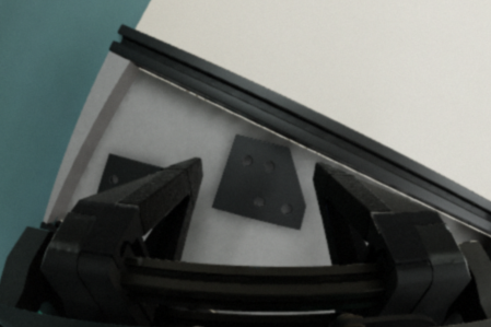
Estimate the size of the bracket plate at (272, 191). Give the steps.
Actual size ≈ 4.9 cm
Opposite edges: (224, 171), (301, 190)
Size in the image = √((301 - 224)² + (190 - 171)²) = 79 px
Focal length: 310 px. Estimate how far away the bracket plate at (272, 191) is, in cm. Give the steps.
Depth = focal length × actual size / size in the image = 310 × 4.9 / 79 = 19.2 cm
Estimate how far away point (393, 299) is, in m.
0.072
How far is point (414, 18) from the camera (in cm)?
98.2
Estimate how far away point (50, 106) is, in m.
0.160
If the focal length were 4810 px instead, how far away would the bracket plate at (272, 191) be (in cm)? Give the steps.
Depth = focal length × actual size / size in the image = 4810 × 4.9 / 79 = 298.3 cm
